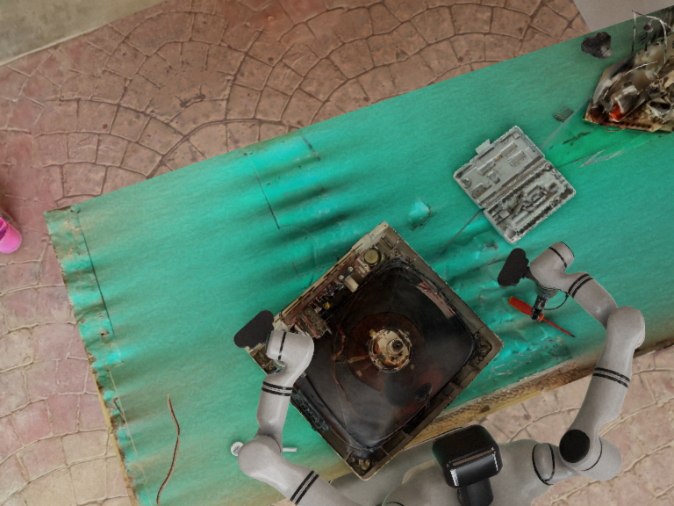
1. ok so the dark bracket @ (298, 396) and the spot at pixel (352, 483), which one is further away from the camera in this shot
the spot at pixel (352, 483)
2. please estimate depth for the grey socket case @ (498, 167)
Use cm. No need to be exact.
about 225 cm
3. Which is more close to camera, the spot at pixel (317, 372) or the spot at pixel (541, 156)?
the spot at pixel (317, 372)
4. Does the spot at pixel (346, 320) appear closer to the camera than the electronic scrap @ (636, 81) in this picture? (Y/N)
Y
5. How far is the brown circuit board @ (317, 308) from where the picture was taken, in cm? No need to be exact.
about 195 cm
